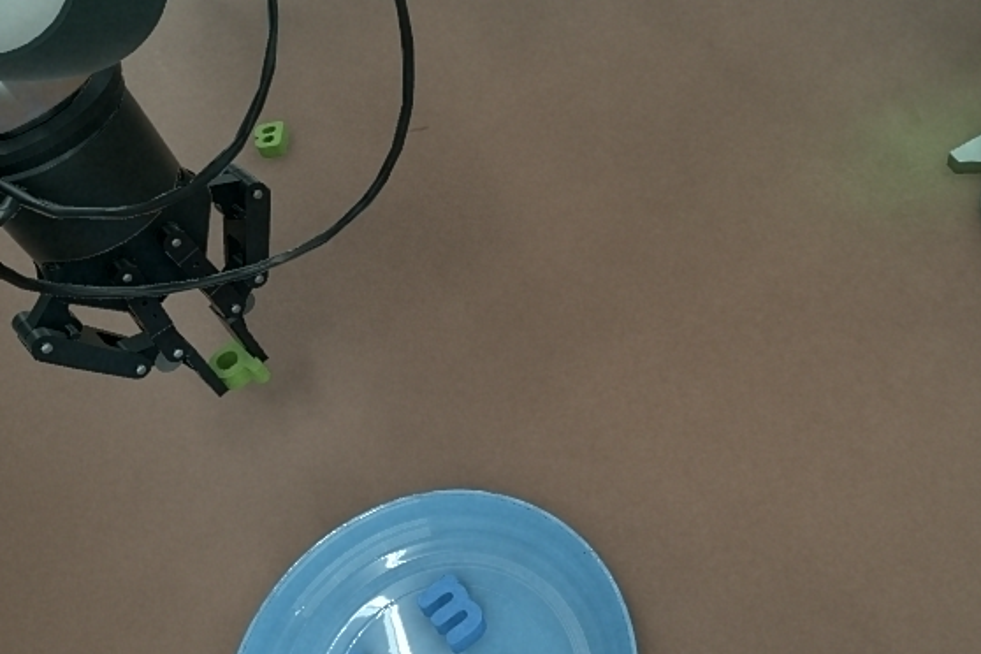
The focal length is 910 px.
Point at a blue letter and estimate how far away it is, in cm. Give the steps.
Location: (447, 603)
Endpoints: (432, 585), (475, 641)
Size in pixels = √((475 − 432)² + (641 − 585)²) = 71 px
Actual size ≈ 3.7 cm
Depth = focal length × actual size / size in pixels = 910 × 3.7 / 71 = 47.4 cm
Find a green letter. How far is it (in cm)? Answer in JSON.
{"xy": [255, 371], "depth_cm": 49.2}
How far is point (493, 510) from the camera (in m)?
0.49
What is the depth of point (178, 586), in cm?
51.5
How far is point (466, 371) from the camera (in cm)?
57.6
